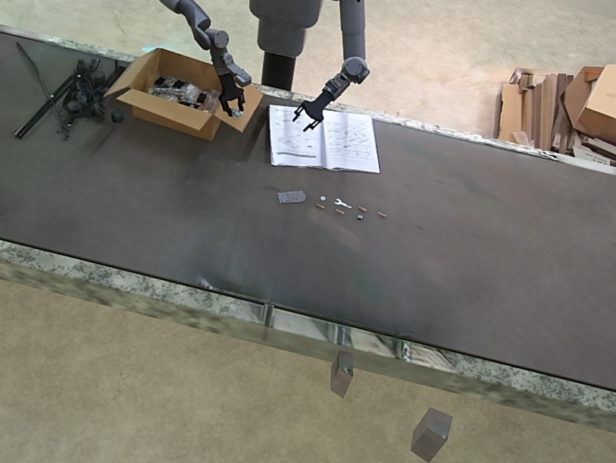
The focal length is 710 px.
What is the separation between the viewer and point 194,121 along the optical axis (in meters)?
2.396

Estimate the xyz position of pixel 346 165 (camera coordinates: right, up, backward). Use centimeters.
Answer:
(13.9, 23.9, -257.7)

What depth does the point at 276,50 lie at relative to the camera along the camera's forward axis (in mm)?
2714

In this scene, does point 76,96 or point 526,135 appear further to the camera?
point 526,135

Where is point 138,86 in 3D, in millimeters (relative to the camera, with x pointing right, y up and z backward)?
(-607, 519, -2527)

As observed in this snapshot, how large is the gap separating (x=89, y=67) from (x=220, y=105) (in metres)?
0.584

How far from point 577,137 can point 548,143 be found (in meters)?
0.149

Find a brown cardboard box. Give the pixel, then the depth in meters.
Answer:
[131, 77], 2.533 meters

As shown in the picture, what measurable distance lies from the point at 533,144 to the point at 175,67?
1957 mm

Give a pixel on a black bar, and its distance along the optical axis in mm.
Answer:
(36, 119), 2498 mm

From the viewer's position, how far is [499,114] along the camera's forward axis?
12.926ft

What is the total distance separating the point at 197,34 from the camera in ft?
7.450

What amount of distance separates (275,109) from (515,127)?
5.578ft

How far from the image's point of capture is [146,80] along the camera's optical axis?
258.1 centimetres

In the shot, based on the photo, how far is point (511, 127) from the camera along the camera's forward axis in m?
3.864

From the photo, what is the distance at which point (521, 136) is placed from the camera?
3.752m

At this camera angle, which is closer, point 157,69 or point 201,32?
point 201,32

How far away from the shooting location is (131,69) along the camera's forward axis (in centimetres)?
262.0

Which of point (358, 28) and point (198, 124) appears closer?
point (198, 124)
